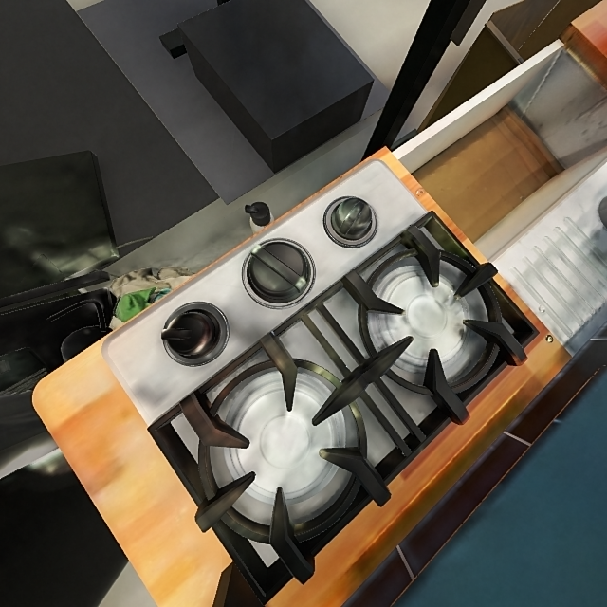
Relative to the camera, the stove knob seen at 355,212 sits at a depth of 15cm.
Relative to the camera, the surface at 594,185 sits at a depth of 21cm.
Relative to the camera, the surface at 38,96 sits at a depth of 76cm.
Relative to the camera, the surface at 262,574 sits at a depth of 13cm.
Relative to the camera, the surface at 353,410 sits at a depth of 13cm.
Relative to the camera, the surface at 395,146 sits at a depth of 82cm.
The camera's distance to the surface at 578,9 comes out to 59cm.
